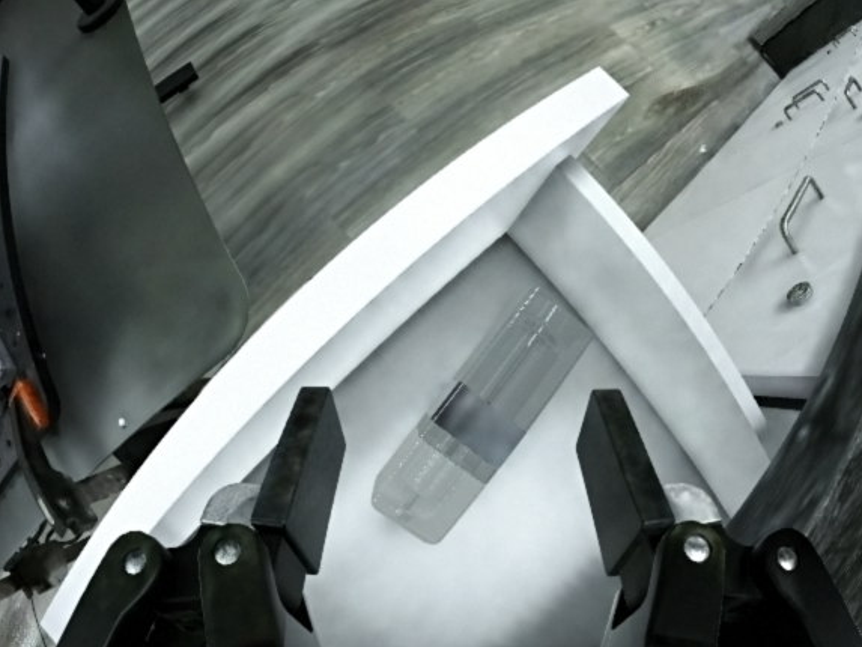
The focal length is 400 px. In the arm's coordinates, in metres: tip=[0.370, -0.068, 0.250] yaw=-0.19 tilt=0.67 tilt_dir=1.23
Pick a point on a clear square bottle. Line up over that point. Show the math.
Clear square bottle: pixel (480, 416)
Spot straight below the gripper: (428, 380)
Offset right in the picture ≈ 0.025 m
Offset up in the picture ≈ -0.017 m
Picture right, in the arm's axes = (cos(yaw), sin(yaw)) = (cos(-0.19), sin(-0.19)) = (0.982, -0.189)
Picture up, in the arm's axes = (-sin(yaw), cos(yaw)) = (0.189, 0.982)
Move = offset right × picture right + offset up × picture up = 0.025 × (0.982, -0.189) + (-0.017) × (0.189, 0.982) = (0.021, -0.021) m
New position = tip + move = (0.370, -0.068) + (0.021, -0.021) = (0.391, -0.089) m
Length of the move = √(0.021² + (-0.021)²) = 0.030 m
Lined up before moving (within 0.02 m)? 0.030 ≥ 0.02, so no
